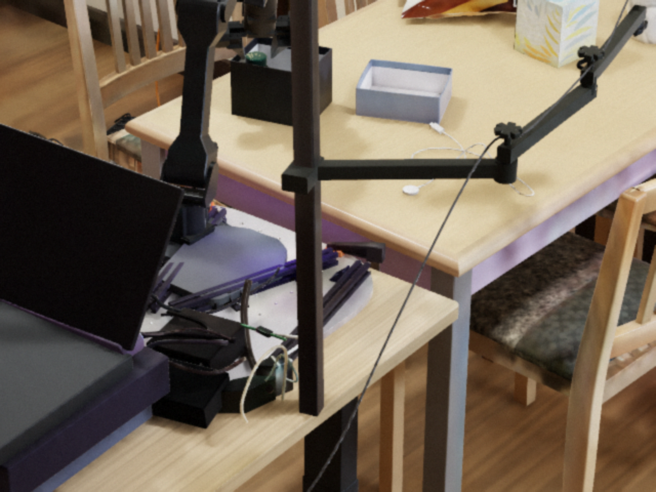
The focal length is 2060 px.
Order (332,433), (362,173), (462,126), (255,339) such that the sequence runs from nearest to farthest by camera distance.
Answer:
(362,173) → (255,339) → (332,433) → (462,126)

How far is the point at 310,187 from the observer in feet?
9.145

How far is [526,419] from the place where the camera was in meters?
4.260

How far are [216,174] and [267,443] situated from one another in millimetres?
568

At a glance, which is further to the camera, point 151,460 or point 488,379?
point 488,379

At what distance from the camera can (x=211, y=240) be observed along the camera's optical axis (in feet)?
11.042

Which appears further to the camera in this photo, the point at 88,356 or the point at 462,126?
the point at 462,126

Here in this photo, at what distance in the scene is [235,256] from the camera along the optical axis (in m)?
3.325

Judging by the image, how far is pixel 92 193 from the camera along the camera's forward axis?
294.1 centimetres

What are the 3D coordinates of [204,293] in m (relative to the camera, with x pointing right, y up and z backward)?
(-0.194, -0.075, -3.229)

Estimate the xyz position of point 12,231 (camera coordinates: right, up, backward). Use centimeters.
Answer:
(-46.1, 2.2, -301.4)

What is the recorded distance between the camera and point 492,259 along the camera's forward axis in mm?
3435

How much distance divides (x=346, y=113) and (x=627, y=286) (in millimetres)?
608

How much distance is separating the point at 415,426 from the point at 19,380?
152.4cm

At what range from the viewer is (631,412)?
428.4 centimetres

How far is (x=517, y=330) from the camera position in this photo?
3691 mm

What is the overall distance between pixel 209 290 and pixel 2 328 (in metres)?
0.397
